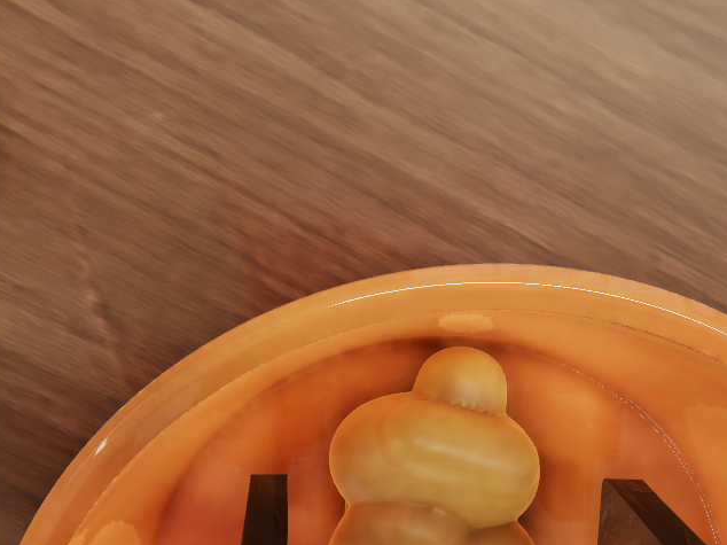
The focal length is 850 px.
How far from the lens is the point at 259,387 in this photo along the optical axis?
162 mm

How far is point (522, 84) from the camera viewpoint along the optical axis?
0.535ft

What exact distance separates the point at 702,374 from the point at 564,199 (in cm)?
4.1

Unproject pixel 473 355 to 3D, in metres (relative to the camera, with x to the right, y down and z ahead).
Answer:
(0.020, 0.015, 0.157)

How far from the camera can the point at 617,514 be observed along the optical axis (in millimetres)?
156

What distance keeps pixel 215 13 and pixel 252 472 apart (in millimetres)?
89

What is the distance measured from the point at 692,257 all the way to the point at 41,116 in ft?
0.42

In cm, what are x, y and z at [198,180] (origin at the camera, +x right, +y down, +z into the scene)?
(-3.2, -1.8, 16.0)

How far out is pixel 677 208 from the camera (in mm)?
170

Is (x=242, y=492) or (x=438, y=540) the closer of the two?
(x=438, y=540)

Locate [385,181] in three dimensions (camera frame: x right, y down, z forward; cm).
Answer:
(0.4, -1.7, 16.4)

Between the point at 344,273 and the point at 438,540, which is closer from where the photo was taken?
the point at 438,540

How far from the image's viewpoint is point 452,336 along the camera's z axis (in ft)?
0.55

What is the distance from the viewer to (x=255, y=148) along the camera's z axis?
0.16 meters

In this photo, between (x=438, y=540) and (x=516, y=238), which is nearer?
(x=438, y=540)

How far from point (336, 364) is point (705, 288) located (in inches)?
2.90

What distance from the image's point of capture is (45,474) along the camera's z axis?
0.547 feet

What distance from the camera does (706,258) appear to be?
172 mm

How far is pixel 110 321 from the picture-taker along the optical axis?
0.535 feet

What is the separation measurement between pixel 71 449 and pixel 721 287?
0.13m

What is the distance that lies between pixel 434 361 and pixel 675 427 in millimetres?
52
